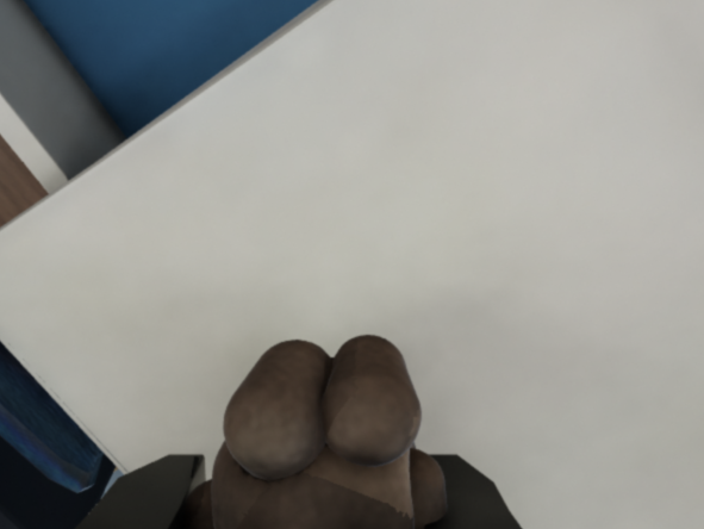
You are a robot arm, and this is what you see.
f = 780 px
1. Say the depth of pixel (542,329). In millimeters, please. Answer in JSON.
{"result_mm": 153}
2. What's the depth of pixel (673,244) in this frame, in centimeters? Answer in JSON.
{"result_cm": 14.7}
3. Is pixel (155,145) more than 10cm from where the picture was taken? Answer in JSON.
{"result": true}
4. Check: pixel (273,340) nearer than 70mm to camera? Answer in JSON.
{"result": false}
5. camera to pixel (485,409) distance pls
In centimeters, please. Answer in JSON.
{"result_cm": 16.0}
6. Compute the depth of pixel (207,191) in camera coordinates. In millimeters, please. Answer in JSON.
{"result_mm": 143}
